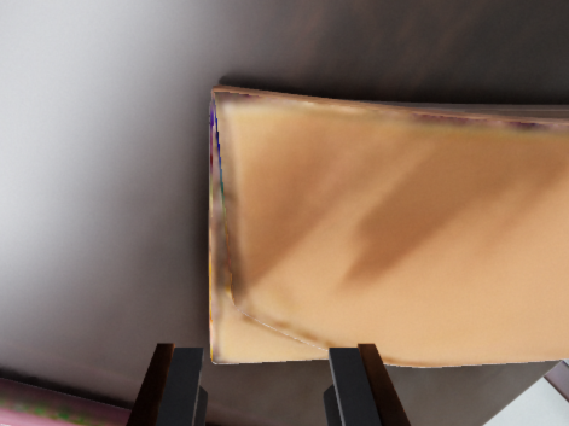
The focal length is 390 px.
Question: Who's farther from the camera here, the surface at (256, 374) or the surface at (477, 389)?
Answer: The surface at (477, 389).

Question: Is the surface at (236, 95) less than 6 cm out from the lens? Write 1 for yes and 0 for no.
Answer: 0

Question: Depth reading at the surface at (125, 40)? [centimetres]
Answer: I'd say 10.5 cm.

Question: Where along the depth axis is the surface at (337, 287), counting from the camera? [centimetres]
Answer: Roughly 14.2 cm from the viewpoint.

Question: What's the z-distance of the surface at (528, 186) from the camera? [centimetres]
Answer: The camera is 14.2 cm from the surface at (528, 186).

